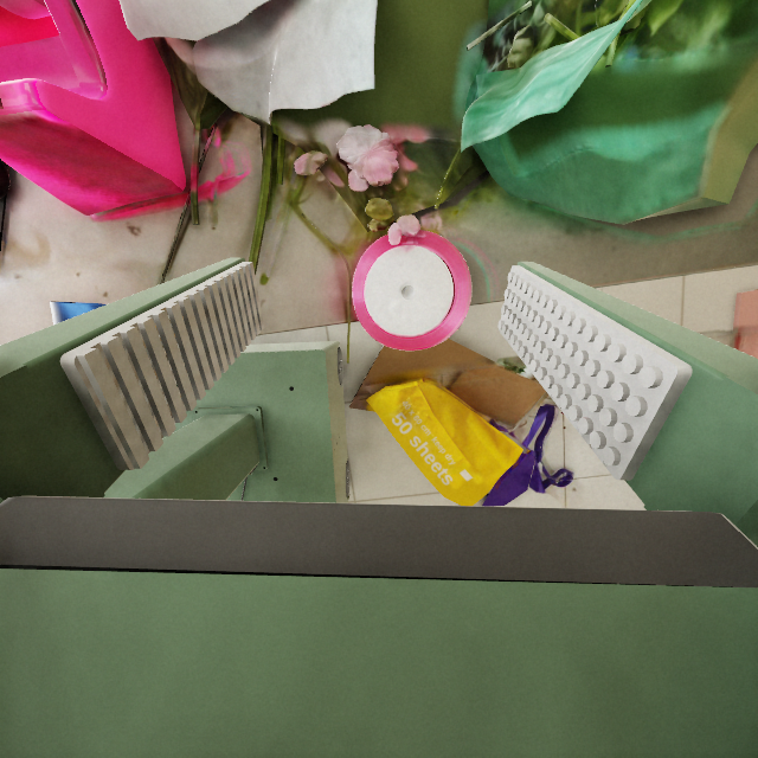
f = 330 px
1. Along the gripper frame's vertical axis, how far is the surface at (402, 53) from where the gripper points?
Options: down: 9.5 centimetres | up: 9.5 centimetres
up: 9.5 centimetres
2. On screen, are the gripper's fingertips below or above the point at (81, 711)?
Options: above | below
above
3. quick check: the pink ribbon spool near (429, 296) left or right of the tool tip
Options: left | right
right
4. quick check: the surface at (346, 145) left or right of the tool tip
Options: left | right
left
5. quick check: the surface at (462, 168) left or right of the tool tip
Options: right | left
right
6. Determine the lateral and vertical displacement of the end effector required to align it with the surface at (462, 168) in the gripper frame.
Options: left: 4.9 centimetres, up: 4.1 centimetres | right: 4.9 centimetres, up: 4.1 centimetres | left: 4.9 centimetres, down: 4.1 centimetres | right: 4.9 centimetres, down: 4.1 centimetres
right: 4.9 centimetres, up: 4.1 centimetres
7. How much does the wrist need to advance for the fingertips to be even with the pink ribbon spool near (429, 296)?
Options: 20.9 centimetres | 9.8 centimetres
9.8 centimetres
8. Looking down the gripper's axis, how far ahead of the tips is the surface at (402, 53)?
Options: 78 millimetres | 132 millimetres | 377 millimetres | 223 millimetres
132 millimetres
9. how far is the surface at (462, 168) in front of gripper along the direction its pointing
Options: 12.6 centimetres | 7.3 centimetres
12.6 centimetres
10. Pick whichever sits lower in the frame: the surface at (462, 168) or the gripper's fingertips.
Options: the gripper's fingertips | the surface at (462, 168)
the gripper's fingertips
